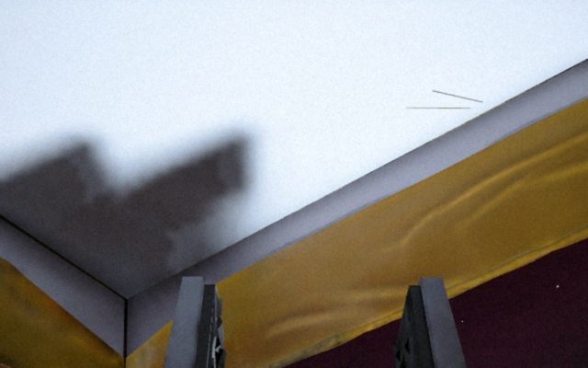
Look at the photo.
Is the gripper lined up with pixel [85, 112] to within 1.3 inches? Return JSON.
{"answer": false}
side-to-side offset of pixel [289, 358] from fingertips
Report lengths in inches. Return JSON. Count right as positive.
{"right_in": -0.2}
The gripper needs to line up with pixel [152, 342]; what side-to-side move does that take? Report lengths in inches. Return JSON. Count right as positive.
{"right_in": -1.9}
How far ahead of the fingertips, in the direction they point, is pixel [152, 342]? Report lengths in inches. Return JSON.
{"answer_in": 1.6}
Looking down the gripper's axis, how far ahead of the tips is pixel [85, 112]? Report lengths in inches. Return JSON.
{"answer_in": 2.3}
